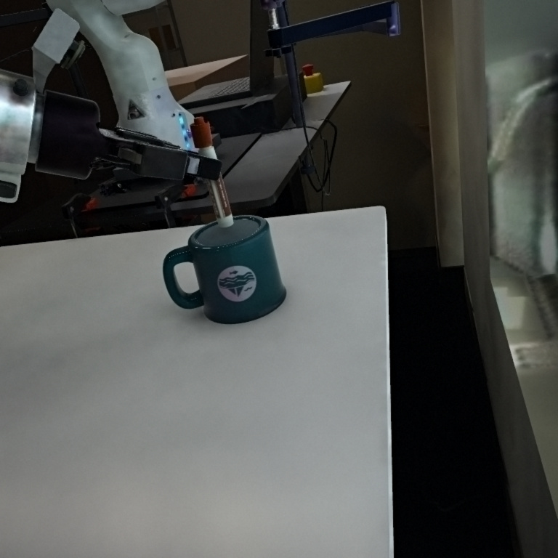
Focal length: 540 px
What is the depth value of the dark teal mug near <258, 288>?
(A) 36.2 cm
(B) 59.3 cm
(C) 97.1 cm
(D) 159.1 cm
-> B
Tell me the distance between the camera and the marker near <218, 190>.
(A) 35.6 cm
(B) 57.7 cm
-> B
Could you estimate how far the surface at <420, 500> is from the camera?
(A) 132.3 cm
(B) 75.1 cm
(C) 409.9 cm
(D) 232.9 cm
-> A
Depth of the surface at <464, 235> from the viewer?
(A) 133.9 cm
(B) 194.9 cm
(C) 92.0 cm
(D) 63.3 cm
-> B
What depth does the camera see the surface at <126, 498> at?
(A) 20.8 cm
(B) 10.7 cm
(C) 79.2 cm
(D) 40.6 cm
-> D
What distance separates the surface at <284, 466> from the camera?
(A) 24.8 cm
(B) 105.9 cm
(C) 40.2 cm
(D) 65.3 cm
-> C
how far away is the surface at <55, 505> from the camera in this shot
(A) 41.4 cm
(B) 87.5 cm
-> A
How far is the dark teal mug near <258, 288> to the marker near <218, 190>?
(A) 5.4 cm
(B) 11.5 cm
(C) 24.8 cm
-> B
